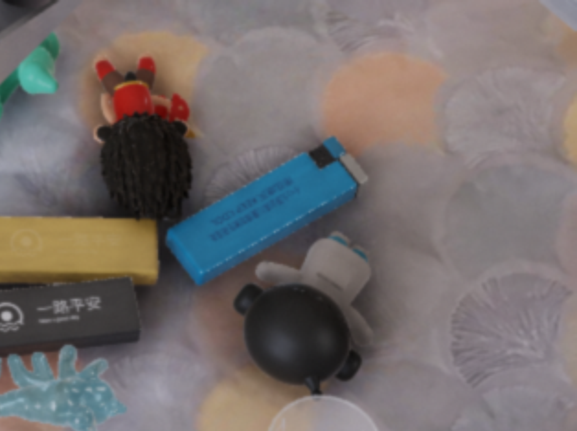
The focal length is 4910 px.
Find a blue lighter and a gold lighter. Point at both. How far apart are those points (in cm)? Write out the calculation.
Blue lighter: pixel (272, 221), depth ~ 186.4 cm
Gold lighter: pixel (63, 261), depth ~ 185.2 cm
Offset across the image ~ 8.1 cm
Depth offset = 186.4 - 185.2 = 1.2 cm
Distance = sqrt(offset across the image**2 + depth offset**2) = sqrt(8.1**2 + 1.2**2) = 8.2 cm
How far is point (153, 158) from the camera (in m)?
1.854
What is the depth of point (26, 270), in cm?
185.0
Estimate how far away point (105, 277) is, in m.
1.855
